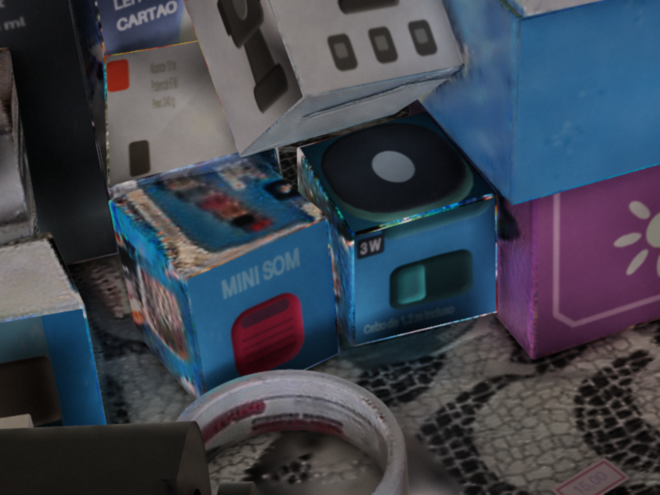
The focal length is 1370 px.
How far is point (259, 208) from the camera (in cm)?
59.7
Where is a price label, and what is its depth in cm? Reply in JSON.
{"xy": [598, 477], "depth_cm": 55.4}
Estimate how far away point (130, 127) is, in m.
0.647
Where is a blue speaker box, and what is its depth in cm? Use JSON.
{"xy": [385, 184], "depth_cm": 60.6}
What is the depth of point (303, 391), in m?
0.584
